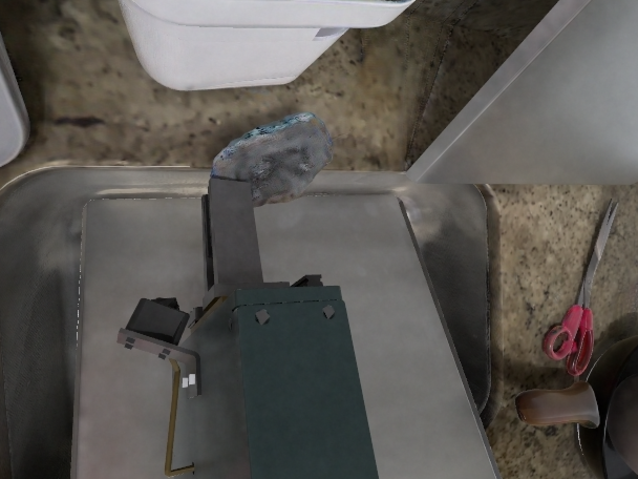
further back: the grey scrubber at pixel (267, 162) or the beige bowl at pixel (626, 425) - the beige bowl
point (519, 412) vs the pink scissors at pixel (571, 328) nearer camera - point (519, 412)
point (194, 87) depth estimate - 0.27 meters
measured depth of point (57, 361) - 0.34 meters
camera-to-point (561, 163) distance - 0.37 meters
point (336, 8)/point (37, 305) closer to camera - point (336, 8)
point (583, 445) camera depth - 0.45 meters
